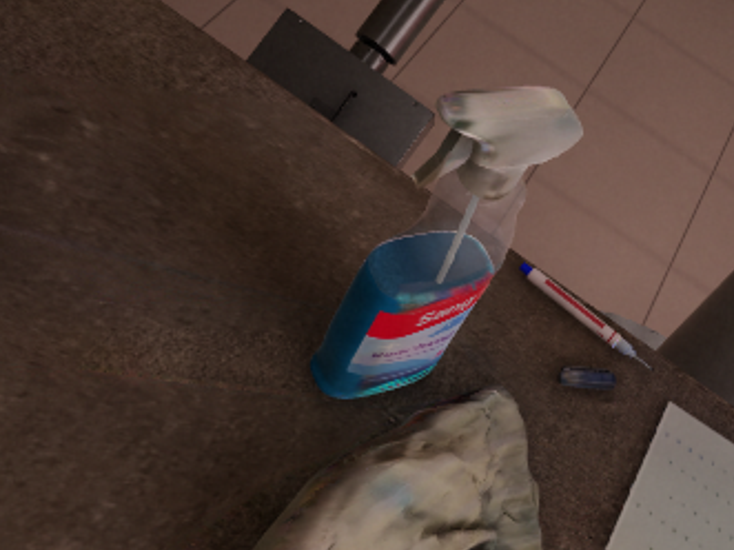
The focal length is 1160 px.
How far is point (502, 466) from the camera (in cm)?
75.5
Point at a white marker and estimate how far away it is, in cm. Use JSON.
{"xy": [542, 284], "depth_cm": 85.8}
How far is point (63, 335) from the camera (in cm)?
68.8
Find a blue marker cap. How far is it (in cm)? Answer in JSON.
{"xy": [604, 380], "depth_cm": 82.5}
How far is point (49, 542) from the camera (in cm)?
61.8
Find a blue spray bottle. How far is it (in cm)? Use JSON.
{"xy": [393, 296], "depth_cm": 64.9}
